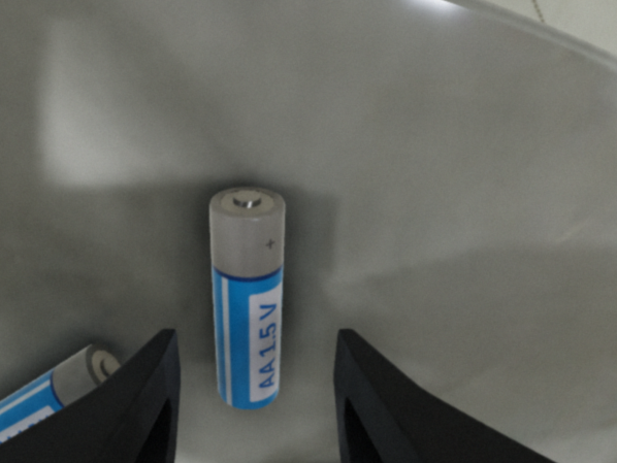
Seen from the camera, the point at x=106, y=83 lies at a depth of 0.094 m.
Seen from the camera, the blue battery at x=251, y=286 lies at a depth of 0.101 m.
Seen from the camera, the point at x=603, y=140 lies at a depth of 0.110 m.
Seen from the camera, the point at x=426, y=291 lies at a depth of 0.124 m.
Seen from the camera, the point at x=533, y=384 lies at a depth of 0.146 m.
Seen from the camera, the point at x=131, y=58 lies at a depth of 0.092 m.
